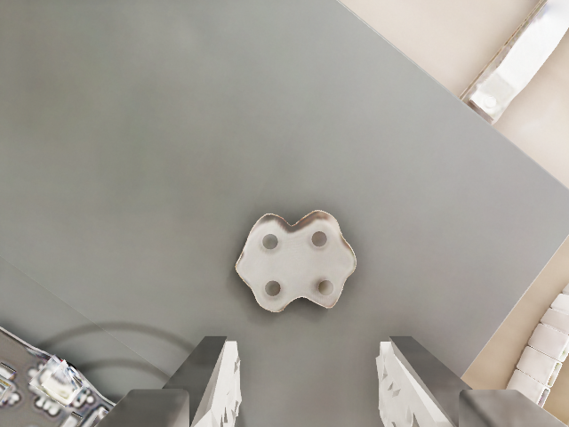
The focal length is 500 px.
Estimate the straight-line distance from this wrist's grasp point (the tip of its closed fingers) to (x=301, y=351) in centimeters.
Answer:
2.7

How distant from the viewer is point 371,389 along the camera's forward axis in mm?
127

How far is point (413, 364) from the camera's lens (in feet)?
0.271

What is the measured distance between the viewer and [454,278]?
0.420ft

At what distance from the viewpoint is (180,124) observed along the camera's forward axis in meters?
0.121

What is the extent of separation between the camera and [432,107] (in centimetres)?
12.6

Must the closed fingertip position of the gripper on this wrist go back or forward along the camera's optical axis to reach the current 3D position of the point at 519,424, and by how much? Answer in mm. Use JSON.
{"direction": "back", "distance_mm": 48}

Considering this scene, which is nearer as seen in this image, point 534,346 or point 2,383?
point 2,383

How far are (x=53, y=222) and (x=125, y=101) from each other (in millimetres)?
34

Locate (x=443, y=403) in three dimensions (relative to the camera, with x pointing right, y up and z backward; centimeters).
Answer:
(2.1, -2.6, -6.7)

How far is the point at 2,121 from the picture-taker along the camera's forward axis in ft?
0.386

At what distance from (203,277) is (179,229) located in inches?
0.52

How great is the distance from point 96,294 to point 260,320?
1.59 inches

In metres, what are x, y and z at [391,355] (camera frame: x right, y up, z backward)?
(0.019, -0.026, -0.090)

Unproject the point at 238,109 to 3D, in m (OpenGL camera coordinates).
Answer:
(-0.011, 0.025, -0.122)

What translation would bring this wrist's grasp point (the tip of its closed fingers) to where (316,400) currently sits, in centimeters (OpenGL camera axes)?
(0.3, -1.5, -2.7)

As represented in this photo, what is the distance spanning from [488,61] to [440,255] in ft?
0.251

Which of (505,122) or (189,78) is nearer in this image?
(189,78)

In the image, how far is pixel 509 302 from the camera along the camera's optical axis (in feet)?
0.425

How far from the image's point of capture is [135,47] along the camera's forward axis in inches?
4.71

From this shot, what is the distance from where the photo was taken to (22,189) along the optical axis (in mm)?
118

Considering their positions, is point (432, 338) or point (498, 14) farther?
point (498, 14)

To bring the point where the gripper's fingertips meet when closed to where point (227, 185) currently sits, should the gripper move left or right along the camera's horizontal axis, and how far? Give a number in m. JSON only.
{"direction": "left", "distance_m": 0.019}

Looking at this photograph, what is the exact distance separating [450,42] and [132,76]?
0.103 meters

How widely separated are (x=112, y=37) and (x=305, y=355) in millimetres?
91
